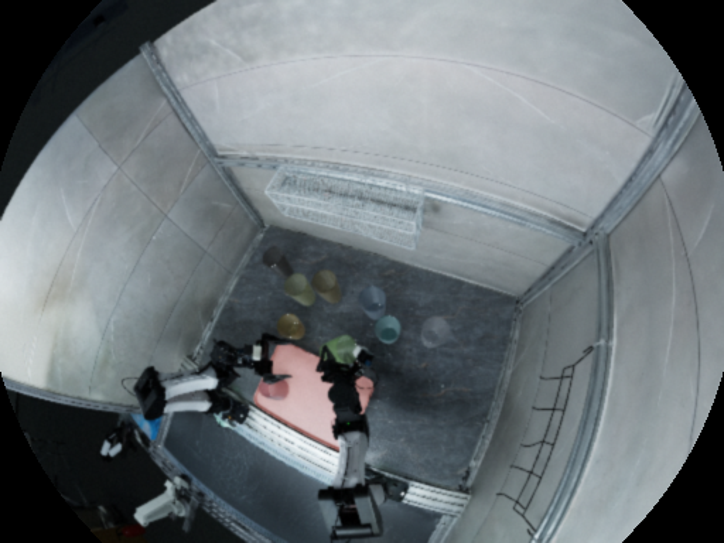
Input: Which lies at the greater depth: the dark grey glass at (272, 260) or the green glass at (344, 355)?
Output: dark grey glass
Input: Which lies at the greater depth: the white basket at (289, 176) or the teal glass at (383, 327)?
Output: teal glass
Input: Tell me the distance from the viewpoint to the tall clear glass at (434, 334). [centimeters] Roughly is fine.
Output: 83
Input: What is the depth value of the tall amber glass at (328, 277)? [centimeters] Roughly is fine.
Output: 90
